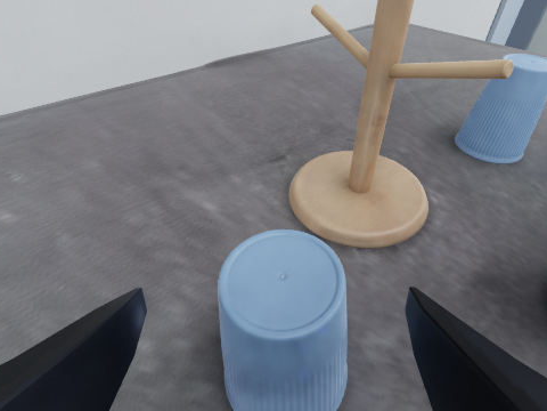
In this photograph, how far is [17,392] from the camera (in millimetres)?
61

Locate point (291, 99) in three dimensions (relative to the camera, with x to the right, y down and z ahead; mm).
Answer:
(32, -176, 505)

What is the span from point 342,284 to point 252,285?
0.04 m

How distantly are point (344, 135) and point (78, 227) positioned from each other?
0.33m

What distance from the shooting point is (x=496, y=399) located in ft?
0.18

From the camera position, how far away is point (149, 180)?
36.1cm

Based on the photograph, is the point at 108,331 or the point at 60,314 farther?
the point at 60,314

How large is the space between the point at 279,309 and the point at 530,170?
38.9cm

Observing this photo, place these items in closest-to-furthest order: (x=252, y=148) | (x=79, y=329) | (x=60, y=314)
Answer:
(x=79, y=329), (x=60, y=314), (x=252, y=148)

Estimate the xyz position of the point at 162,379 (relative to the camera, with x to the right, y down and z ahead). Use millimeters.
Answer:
(-72, 115, 205)

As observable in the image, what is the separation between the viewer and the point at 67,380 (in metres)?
0.07

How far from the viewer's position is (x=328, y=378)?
0.482ft

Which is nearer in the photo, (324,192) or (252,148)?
(324,192)

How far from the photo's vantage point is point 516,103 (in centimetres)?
31.4

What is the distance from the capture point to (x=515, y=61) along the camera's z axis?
0.32 m

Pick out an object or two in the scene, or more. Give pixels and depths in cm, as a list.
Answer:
- wooden cup rack [334, 203]: 30.0 cm

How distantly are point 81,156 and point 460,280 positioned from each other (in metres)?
0.45

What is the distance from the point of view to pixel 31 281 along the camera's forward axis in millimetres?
268
